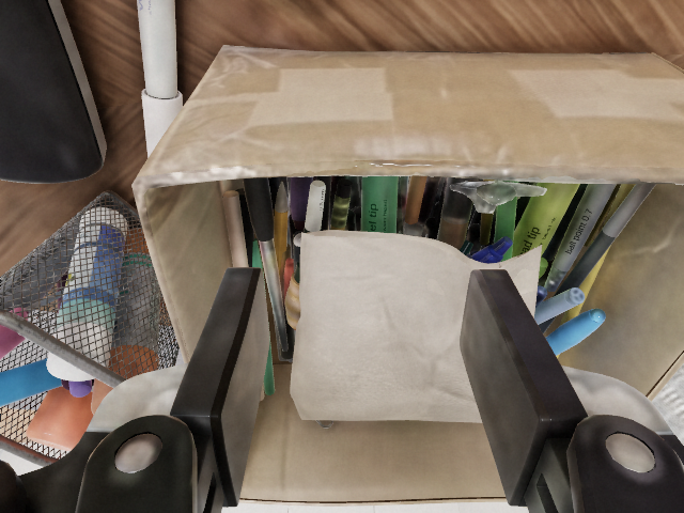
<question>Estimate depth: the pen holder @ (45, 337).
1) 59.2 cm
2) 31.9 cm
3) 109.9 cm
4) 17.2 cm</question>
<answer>4) 17.2 cm</answer>
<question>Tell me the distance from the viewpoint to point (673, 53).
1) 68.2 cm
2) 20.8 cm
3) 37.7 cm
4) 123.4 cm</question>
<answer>2) 20.8 cm</answer>
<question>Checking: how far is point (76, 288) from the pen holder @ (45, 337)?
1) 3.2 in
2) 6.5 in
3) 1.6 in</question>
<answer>3) 1.6 in</answer>
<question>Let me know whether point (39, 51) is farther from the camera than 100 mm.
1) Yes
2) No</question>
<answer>1) Yes</answer>
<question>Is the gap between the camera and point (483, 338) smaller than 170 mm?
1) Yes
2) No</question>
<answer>1) Yes</answer>
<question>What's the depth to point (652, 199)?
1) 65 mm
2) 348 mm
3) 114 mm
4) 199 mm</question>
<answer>4) 199 mm</answer>
